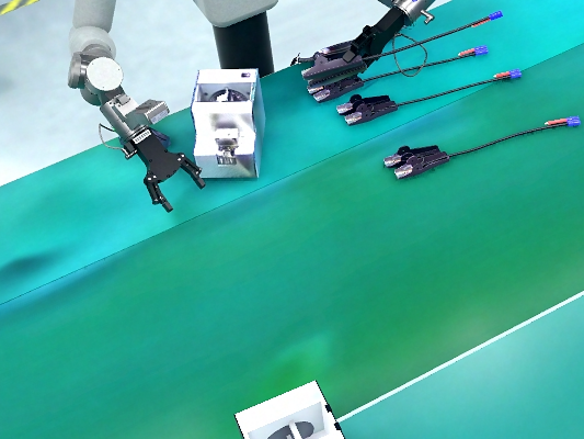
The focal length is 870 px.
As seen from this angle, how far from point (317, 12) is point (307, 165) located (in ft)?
5.44

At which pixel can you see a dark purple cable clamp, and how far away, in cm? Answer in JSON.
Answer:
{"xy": [424, 159], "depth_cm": 175.7}

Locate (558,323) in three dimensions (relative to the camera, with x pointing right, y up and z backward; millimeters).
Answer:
(462, -180, -1507)

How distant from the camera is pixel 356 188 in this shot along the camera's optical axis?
5.733ft

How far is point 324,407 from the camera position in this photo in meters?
1.27

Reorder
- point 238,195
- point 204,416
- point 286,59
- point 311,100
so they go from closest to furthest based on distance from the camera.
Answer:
point 204,416 → point 238,195 → point 311,100 → point 286,59

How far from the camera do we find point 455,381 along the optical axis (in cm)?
145.4

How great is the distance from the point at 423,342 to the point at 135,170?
28.20 inches

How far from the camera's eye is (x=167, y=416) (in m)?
1.47

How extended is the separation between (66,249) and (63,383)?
0.30 meters

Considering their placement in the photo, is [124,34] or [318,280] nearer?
[318,280]

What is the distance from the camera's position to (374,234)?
1.67 m

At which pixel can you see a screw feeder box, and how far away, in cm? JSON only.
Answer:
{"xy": [226, 137], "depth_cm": 171.8}

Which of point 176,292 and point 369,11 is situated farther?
point 369,11

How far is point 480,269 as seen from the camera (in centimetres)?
159.7

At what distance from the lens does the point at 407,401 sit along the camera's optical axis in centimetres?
144.0

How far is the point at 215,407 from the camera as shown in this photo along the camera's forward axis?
1.47 meters

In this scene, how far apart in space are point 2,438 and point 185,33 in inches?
83.70

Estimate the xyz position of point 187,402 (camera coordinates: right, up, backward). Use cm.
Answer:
(-17.7, -31.1, -147.8)
